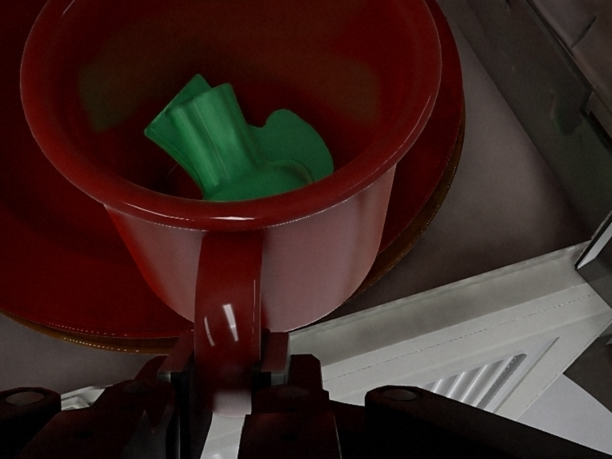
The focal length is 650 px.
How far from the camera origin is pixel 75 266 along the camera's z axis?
0.835 feet

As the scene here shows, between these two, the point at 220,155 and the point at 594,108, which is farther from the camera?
the point at 594,108

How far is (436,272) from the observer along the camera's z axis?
10.96 inches

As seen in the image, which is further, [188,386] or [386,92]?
[386,92]

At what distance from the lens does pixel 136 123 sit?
19.3 cm

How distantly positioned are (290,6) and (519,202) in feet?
0.532

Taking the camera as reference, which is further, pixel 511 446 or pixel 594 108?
pixel 594 108

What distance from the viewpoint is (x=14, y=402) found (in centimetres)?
10.2

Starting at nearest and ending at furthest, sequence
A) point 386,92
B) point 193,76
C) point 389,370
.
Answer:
point 386,92 → point 193,76 → point 389,370

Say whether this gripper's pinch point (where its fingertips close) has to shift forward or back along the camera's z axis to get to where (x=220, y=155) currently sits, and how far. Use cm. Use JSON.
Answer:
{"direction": "forward", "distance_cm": 2.2}

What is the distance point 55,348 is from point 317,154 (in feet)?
0.457

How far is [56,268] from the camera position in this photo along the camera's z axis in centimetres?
25.3

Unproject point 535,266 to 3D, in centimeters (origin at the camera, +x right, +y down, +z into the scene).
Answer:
(8.3, 1.3, 23.3)

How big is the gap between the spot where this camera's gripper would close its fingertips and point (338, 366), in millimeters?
71

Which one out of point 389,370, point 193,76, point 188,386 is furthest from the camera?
point 389,370

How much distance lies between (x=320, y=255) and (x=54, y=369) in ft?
0.511

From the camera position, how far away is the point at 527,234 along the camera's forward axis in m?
0.287

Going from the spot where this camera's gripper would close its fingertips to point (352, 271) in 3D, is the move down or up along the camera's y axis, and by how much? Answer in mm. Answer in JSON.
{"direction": "up", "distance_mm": 22}

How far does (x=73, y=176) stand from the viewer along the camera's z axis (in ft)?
0.411

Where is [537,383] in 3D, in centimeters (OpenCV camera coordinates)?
(12.6, 8.4, 35.5)

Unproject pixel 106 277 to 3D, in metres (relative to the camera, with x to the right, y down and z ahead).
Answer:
(-0.077, 0.019, 0.251)

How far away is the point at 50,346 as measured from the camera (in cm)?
26.4

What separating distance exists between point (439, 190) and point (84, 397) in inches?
6.21

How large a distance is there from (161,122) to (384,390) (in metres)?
0.108

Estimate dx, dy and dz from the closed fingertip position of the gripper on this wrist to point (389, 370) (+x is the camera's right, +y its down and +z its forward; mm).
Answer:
(47, 20, 87)

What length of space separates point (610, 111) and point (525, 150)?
61mm

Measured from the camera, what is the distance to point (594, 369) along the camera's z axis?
5.160ft
